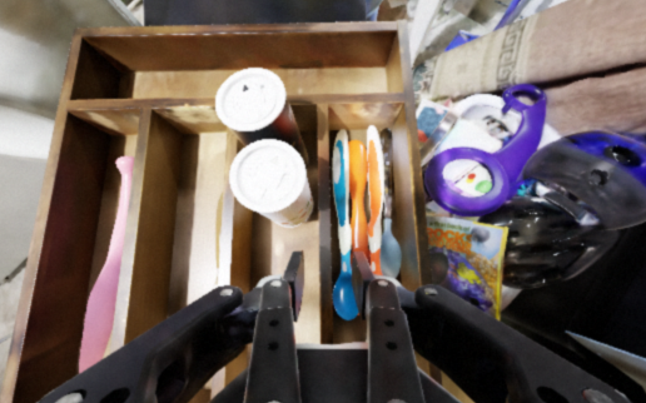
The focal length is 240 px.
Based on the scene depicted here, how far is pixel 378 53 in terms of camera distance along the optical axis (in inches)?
9.03

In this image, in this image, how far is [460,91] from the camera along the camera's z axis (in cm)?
76.2

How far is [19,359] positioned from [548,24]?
3.267 ft

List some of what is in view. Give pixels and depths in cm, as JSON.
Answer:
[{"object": "grey-blue spoon", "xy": [386, 260], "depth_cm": 19.9}, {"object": "baby spoon", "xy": [343, 309], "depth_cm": 18.9}, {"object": "white jar", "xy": [279, 179], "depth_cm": 13.3}, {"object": "orange spoon", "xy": [374, 169], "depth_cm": 21.3}, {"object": "purple plastic ring", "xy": [501, 177], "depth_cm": 55.1}, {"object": "helmet", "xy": [542, 233], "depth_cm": 47.5}]

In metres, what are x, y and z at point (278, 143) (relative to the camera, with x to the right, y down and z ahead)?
(-0.025, -0.033, 0.137)

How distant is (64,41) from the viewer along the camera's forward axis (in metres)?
0.27

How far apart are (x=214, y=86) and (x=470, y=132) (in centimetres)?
64.3

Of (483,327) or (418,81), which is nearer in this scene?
(483,327)

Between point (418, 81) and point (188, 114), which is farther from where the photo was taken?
point (418, 81)

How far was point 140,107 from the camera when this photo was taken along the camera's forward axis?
0.639ft

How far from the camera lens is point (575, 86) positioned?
586mm

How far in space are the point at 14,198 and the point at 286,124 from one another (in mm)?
1063

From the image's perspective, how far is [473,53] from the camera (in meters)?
0.73

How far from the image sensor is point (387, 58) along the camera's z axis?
235 mm

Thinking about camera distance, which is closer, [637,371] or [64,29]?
[64,29]

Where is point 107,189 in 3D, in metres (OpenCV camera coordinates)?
(-0.199, -0.011, 0.226)

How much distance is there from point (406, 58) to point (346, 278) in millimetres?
187

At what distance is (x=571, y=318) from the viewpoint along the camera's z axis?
53.1cm
